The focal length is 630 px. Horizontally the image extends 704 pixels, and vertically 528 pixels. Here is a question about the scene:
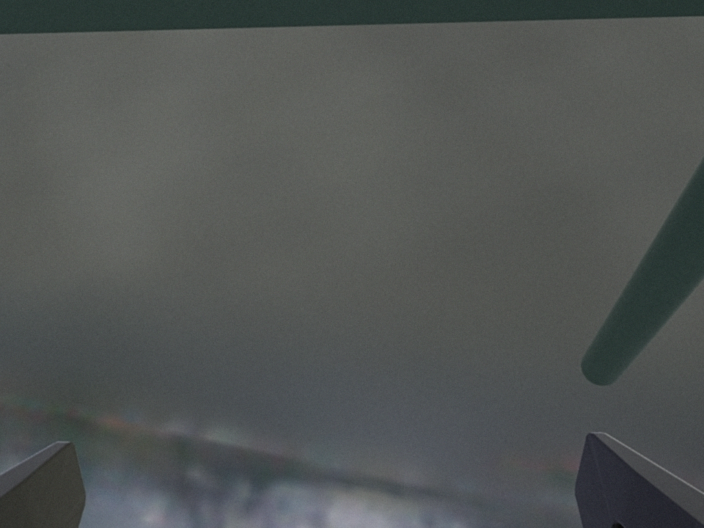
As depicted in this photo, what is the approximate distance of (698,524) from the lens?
7.6 centimetres

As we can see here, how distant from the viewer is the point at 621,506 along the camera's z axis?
9.5 cm

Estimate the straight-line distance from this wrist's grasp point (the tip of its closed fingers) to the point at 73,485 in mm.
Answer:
44

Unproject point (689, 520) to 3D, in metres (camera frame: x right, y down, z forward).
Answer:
(0.042, 0.032, 0.078)

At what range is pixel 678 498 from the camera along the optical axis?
8.2cm

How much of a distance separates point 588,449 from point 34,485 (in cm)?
8.9

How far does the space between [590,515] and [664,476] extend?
21 mm

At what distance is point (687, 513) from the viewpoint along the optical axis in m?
0.08

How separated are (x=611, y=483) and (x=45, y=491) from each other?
88 mm

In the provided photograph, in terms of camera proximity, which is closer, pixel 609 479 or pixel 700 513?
pixel 700 513

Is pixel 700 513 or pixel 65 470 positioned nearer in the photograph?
pixel 700 513

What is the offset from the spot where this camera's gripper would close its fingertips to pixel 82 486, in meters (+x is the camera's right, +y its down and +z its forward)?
(-0.044, 0.004, 0.001)

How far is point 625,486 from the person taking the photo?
0.09m

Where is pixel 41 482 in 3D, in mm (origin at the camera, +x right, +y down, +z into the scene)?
(-48, 34, 97)

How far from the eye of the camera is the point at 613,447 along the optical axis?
0.329 ft

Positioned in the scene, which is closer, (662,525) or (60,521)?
(662,525)

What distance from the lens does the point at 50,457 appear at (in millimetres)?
100

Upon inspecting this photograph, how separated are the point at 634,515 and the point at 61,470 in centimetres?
9.0

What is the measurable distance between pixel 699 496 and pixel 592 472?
0.02 metres

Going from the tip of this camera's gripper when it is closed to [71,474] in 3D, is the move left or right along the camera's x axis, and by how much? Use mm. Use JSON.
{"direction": "left", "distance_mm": 44}

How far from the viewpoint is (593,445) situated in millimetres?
105

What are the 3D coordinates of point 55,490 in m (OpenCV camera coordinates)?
(-0.048, 0.037, 0.101)

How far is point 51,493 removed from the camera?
0.10m
